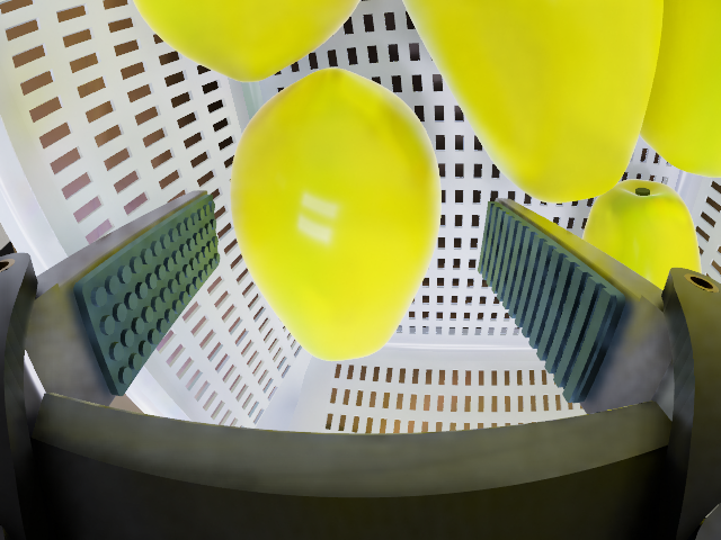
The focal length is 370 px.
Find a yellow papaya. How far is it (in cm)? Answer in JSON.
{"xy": [372, 215], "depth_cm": 8.7}
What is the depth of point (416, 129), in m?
0.092
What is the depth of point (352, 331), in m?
0.118
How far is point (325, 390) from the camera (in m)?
0.201
